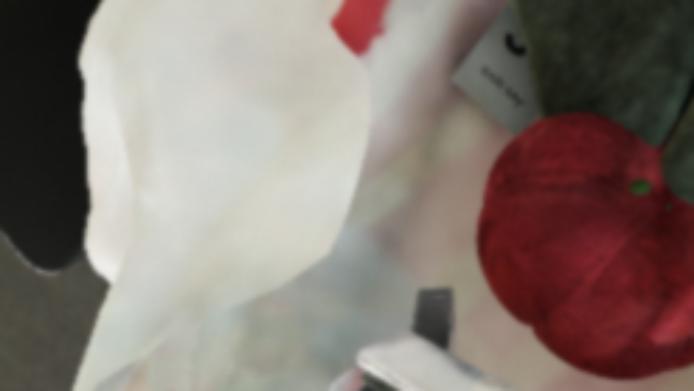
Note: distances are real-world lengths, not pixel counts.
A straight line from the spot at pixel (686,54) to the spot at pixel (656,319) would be 0.066 meters long.
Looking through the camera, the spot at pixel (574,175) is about 0.182 meters away.
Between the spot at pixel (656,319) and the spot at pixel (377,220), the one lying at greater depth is the spot at pixel (377,220).
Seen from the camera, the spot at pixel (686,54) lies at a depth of 0.185 meters.
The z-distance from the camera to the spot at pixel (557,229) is 0.176 meters.
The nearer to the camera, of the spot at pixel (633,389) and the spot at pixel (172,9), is the spot at pixel (172,9).
